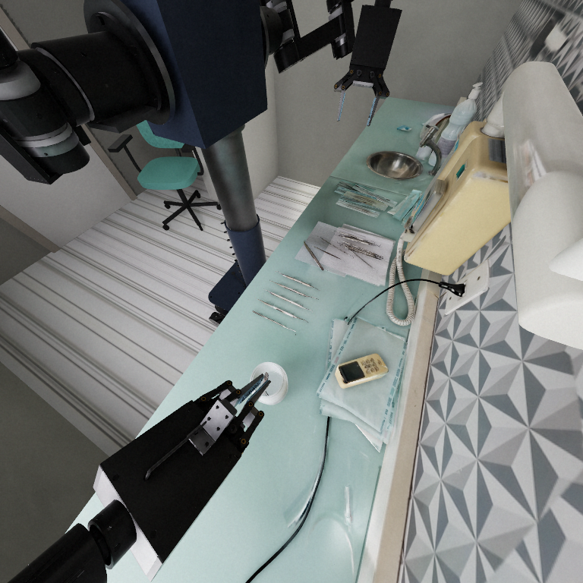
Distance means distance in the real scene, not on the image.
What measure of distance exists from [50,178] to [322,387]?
64.0cm

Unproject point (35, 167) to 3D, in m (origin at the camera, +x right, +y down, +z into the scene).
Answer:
(-0.400, -0.194, 0.308)

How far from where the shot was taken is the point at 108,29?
13.17 inches

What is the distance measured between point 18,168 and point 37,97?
0.12 metres

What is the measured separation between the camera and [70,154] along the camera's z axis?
333 millimetres

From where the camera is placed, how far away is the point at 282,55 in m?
0.67

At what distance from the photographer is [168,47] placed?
35.7 cm

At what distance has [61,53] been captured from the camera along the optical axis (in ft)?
0.95

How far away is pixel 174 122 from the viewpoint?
1.551ft

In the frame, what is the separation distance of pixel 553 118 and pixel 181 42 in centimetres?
59.6

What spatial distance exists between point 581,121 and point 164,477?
61.4 cm

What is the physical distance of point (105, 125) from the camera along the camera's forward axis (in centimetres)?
36.3

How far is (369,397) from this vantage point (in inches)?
17.40

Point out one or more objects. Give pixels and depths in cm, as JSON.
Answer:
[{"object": "grey handset", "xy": [420, 215], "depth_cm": 51.5}, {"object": "yellow remote control", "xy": [361, 371], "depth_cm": 45.5}, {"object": "white paper towels", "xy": [366, 273], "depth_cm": 66.7}, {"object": "steel sink", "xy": [379, 165], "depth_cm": 115.3}, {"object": "black power cord", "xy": [327, 427], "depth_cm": 44.1}]

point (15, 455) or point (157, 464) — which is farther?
point (15, 455)

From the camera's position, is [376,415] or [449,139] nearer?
[376,415]

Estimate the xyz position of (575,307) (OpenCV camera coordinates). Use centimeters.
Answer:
(18.8, 1.1, 13.0)

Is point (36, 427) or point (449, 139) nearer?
point (449, 139)
